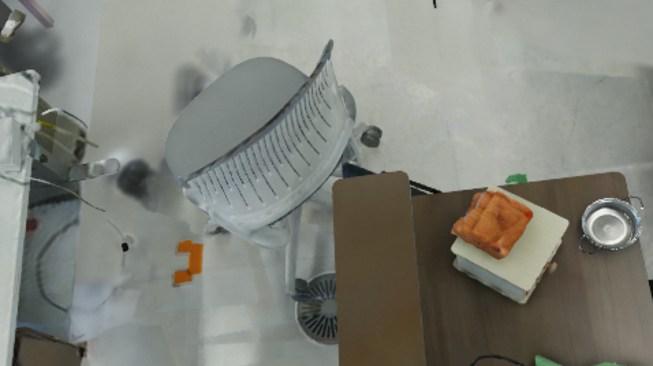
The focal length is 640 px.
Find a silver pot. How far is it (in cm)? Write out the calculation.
Position in the image: (603, 217)
Edges: (607, 198), (614, 251)
Size in the image = √((614 - 607)² + (251 - 198)²) = 53 px
Actual size ≈ 10.2 cm
Depth = focal length · actual size / size in the image = 640 · 10.2 / 53 = 123.2 cm
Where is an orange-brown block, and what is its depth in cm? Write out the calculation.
Position in the image: (495, 212)
Edges: (477, 248), (508, 195)
Size in the image = √((508 - 477)² + (248 - 195)²) = 61 px
Actual size ≈ 10.5 cm
Depth = focal length · actual size / size in the image = 640 · 10.5 / 61 = 110.2 cm
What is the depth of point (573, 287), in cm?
116.9
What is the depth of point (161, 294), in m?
2.163
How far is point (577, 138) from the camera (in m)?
2.007
